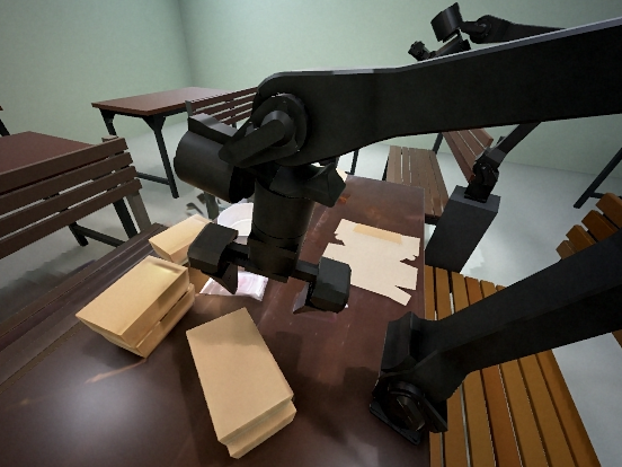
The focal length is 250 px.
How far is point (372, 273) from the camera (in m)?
0.549
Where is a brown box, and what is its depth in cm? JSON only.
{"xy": [240, 378], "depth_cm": 27.8}
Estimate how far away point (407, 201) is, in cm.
81.8
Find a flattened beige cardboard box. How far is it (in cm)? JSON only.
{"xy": [367, 243], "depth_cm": 63.3}
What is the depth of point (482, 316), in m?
0.212
